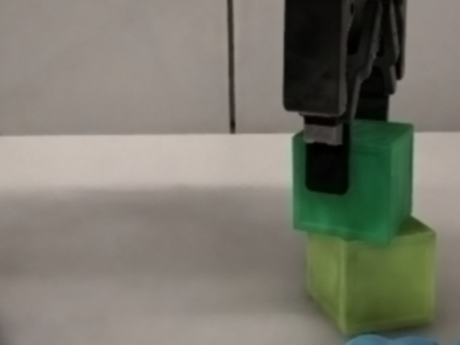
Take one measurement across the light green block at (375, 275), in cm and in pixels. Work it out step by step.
Real size ~ 7.7 cm
Opposite edges: (307, 286), (434, 267)
Size in the image = sqrt((434 - 307)**2 + (286 - 267)**2) = 128 px
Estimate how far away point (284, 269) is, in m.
0.467
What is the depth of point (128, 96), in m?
0.840
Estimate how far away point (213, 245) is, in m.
0.508
